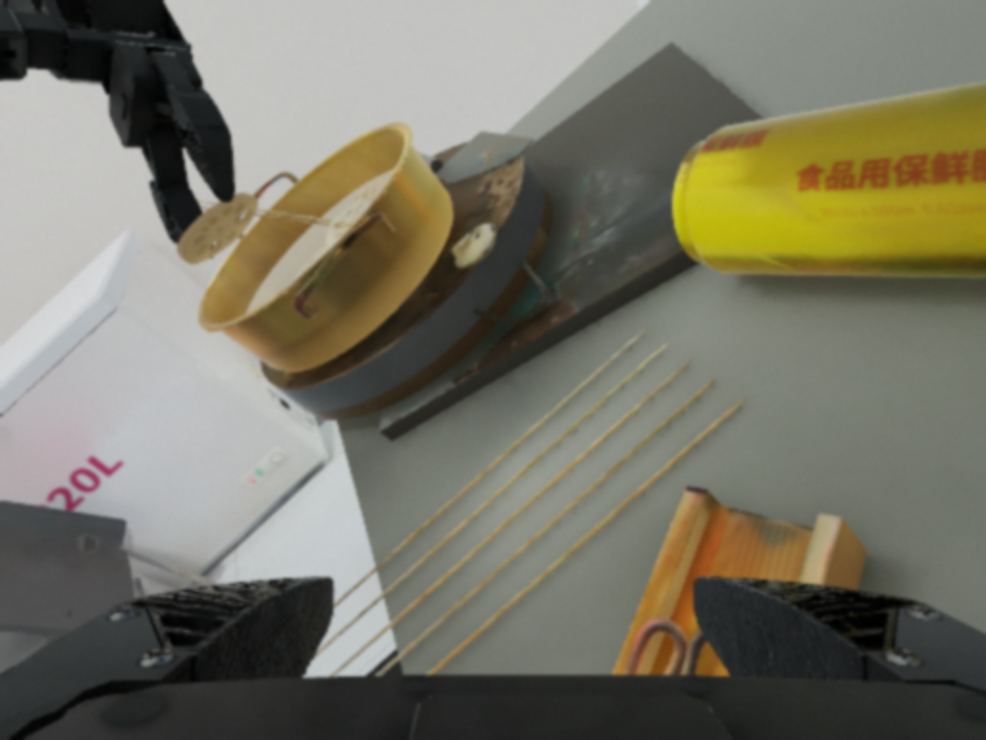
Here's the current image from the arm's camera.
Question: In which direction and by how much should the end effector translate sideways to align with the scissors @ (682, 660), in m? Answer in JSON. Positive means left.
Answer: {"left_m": -0.086}

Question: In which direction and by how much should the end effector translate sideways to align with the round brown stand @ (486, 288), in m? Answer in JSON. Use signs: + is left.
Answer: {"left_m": 0.012}

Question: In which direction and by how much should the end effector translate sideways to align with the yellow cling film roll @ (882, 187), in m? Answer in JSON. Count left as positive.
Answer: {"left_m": -0.209}

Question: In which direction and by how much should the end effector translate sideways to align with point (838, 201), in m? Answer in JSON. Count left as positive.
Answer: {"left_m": -0.195}

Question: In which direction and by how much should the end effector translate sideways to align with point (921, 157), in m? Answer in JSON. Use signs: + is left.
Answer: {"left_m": -0.221}

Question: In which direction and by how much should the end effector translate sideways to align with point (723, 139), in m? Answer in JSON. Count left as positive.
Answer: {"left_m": -0.152}

